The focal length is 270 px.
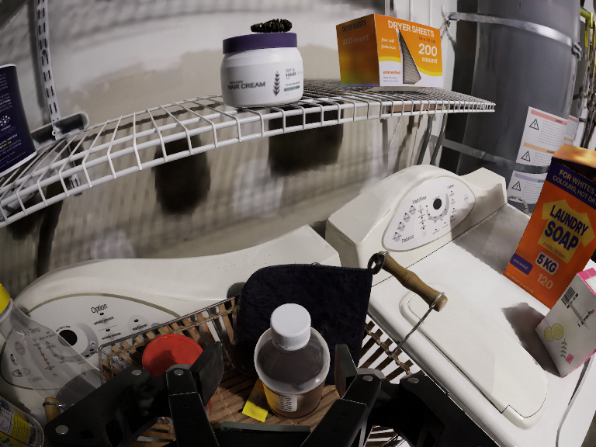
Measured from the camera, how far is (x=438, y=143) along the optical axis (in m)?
0.87

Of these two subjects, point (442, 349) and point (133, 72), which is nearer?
point (442, 349)

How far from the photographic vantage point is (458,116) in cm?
107.9

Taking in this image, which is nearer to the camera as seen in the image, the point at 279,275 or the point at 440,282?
the point at 279,275

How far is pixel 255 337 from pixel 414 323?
0.25m

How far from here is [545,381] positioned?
9.67 inches

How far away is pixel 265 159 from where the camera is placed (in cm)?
65.3

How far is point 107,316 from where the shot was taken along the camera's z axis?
28.0 cm

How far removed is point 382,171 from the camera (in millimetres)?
937

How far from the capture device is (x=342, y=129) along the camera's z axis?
74.0 cm

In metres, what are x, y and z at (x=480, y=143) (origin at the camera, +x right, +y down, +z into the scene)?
(0.708, -0.308, 0.849)

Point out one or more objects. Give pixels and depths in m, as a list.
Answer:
- white jar (244, 84): 0.264 m
- white laundry machine (508, 378): 0.271 m
- orange box (385, 56): 0.350 m

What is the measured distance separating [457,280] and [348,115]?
20.78 inches

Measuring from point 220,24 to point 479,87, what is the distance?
93.9cm

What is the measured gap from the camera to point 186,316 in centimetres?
30.2

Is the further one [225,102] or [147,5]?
[147,5]

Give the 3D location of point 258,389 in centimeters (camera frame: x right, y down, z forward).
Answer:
(-5.2, 21.7, 30.3)

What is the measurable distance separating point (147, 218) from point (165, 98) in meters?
0.27
